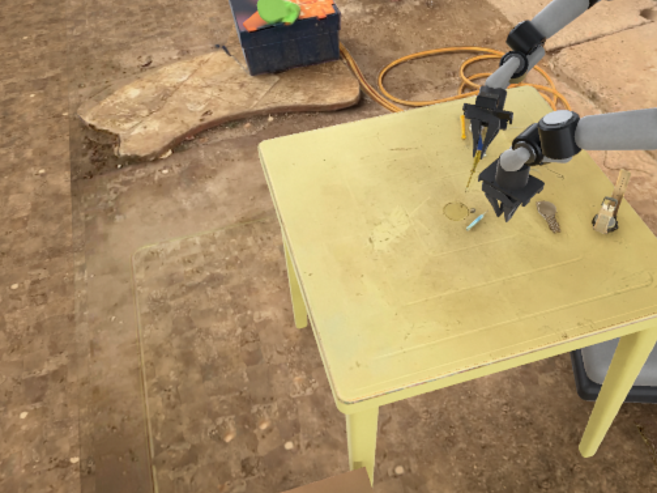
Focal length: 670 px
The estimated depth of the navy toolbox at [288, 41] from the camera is 9.0 feet.
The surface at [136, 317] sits 6.7 feet from the camera.
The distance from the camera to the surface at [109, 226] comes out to 7.6 feet.
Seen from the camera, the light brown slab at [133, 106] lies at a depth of 8.8 feet.
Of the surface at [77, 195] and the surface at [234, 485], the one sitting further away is the surface at [77, 195].
